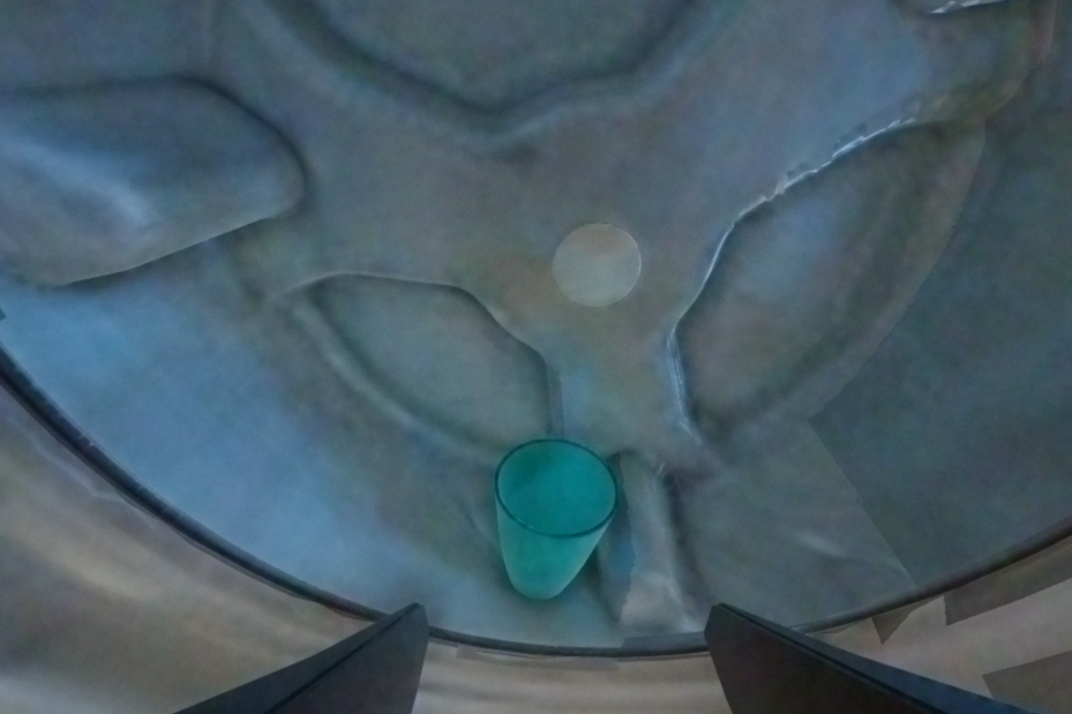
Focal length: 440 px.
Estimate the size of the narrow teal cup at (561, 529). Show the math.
True size ≈ 5.0 cm
Endpoints: (551, 438), (567, 584)
Apparent size = √((567 − 551)² + (584 − 438)²) = 147 px
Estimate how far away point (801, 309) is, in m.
0.16
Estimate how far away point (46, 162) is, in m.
0.07
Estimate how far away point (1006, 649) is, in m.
0.11
